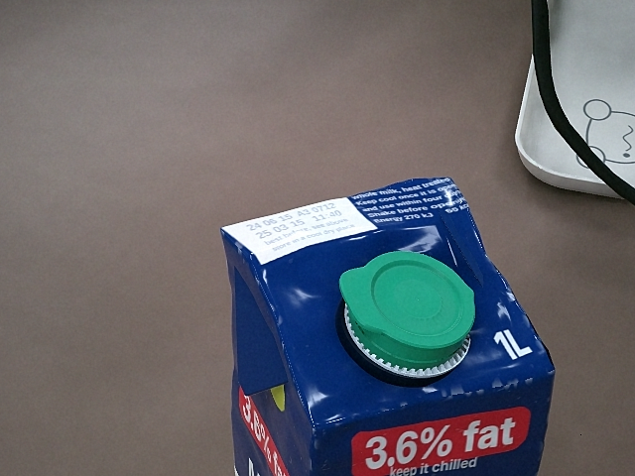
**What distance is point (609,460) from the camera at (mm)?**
about 558 mm

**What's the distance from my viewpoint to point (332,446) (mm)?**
about 329 mm

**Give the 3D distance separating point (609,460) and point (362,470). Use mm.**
about 249 mm

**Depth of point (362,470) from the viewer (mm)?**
about 340 mm

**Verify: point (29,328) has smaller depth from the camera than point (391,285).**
no

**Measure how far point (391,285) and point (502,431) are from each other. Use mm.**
about 54 mm

